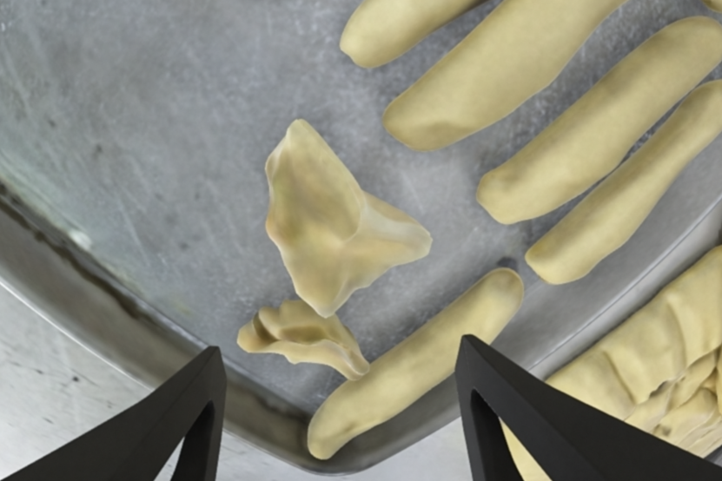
in-plane offset from the tool axis to the dough strip at <532, 31> (millimeters): right: 62; up: 85
end effector approach distance the dough strip at <532, 31> (millimeters): 50
gap fingertips the yellow dough strip at <361, 405> (millimeters): 108
fingertip plane to point <717, 372> (millimeters): 64
in-plane offset from the tool axis to point <717, 372> (millimeters): right: 290; down: 114
point <594, 403> left-right relation to gripper: right
axial distance tip to point <594, 403> (millimeters): 70
